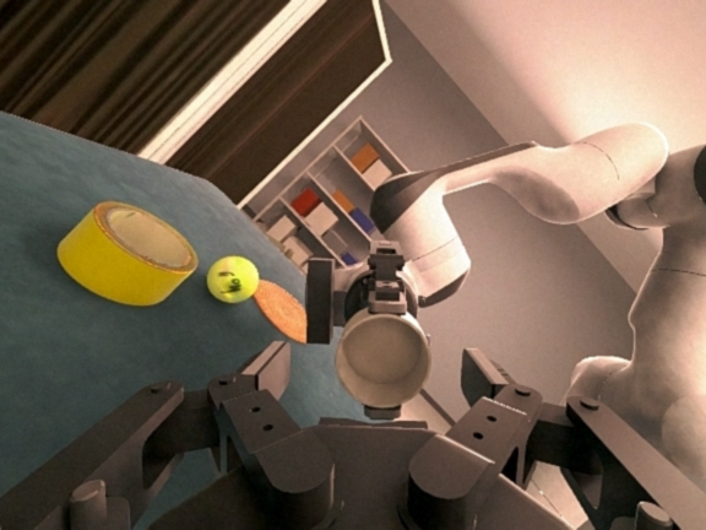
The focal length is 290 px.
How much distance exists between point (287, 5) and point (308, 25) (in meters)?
0.55

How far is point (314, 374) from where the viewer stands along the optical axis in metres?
0.48

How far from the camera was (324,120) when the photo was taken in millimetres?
1723

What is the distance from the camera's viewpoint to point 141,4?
66.1 centimetres

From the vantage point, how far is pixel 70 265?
0.28 m

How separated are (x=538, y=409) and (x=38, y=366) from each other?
29.1 cm

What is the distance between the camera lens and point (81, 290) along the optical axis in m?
0.28

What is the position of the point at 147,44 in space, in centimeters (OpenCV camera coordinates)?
(-46.0, -50.2, 71.8)

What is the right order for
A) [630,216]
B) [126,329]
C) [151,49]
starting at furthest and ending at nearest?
[151,49] → [630,216] → [126,329]

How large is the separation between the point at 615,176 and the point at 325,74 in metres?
1.51

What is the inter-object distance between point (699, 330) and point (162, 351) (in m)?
0.64

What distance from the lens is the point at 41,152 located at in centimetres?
38.1

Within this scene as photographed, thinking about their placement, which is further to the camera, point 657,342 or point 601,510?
point 657,342

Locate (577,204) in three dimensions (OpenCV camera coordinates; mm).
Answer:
(306, -81, 367)

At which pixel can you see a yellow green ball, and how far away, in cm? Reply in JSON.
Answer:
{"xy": [224, 276], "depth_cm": 40.1}

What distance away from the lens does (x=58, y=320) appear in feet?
0.80

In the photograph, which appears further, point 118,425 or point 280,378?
point 280,378

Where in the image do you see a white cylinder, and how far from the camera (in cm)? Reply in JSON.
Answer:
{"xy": [387, 373], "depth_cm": 18.9}

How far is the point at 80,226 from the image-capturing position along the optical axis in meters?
0.29
